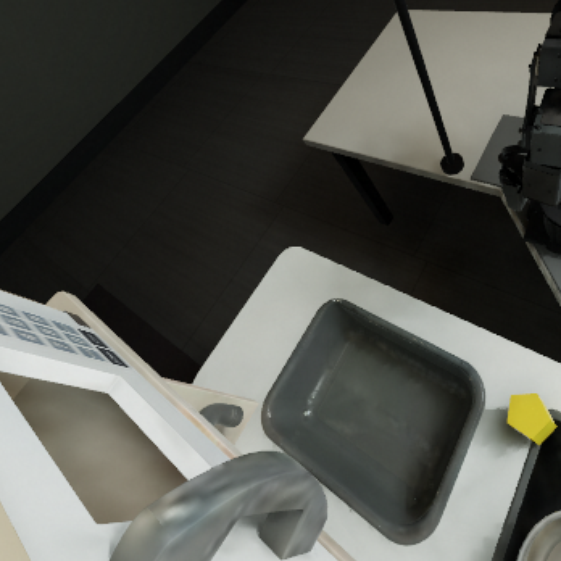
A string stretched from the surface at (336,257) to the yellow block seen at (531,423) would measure 94.9 centimeters.
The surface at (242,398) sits 54.9 centimeters from the camera.
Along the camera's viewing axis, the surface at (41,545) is 13.4 centimeters out.
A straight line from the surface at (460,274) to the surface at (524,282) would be 16.8 centimeters long.
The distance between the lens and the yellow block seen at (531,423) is 35.0 centimeters.
